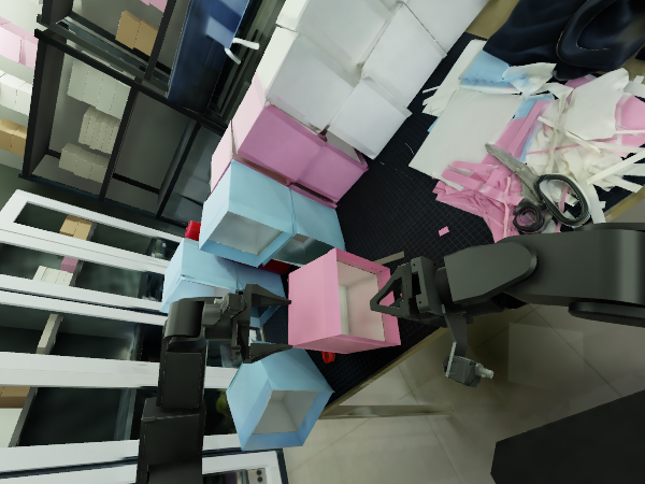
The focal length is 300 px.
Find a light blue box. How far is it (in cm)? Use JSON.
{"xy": [283, 406], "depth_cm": 77.9}
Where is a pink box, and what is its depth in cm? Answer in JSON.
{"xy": [281, 154], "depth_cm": 66.5}
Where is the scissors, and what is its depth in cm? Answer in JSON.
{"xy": [530, 184], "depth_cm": 44.1}
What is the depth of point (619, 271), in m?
0.231
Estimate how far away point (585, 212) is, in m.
0.381
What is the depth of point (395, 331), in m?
0.574
